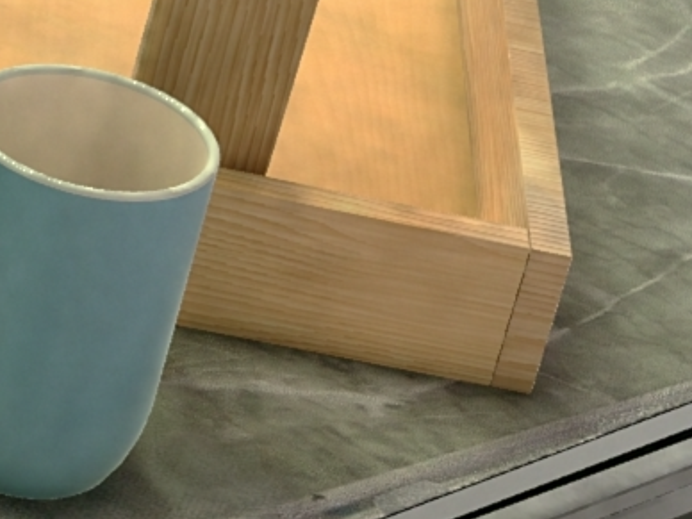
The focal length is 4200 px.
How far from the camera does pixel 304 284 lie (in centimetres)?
131.4

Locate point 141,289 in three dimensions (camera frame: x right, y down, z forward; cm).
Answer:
(-5.7, 0.9, 117.9)

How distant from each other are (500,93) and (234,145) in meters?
0.151

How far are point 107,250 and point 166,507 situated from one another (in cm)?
10.0

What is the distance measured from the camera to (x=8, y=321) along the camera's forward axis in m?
1.178

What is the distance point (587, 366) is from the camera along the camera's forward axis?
136.1cm

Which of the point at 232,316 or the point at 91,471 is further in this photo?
the point at 232,316

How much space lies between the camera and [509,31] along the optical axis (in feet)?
4.730

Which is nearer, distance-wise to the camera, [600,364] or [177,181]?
[177,181]

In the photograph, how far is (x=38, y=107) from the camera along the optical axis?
1218 millimetres

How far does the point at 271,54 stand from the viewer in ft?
4.230

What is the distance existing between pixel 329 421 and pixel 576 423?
0.281ft

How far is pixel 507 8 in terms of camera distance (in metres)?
1.458

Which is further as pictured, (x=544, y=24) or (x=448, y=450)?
(x=544, y=24)

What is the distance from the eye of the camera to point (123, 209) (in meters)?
1.159

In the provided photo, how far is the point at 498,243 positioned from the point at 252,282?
3.07 inches

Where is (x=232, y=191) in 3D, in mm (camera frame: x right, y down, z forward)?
(-35, -21, 1297)
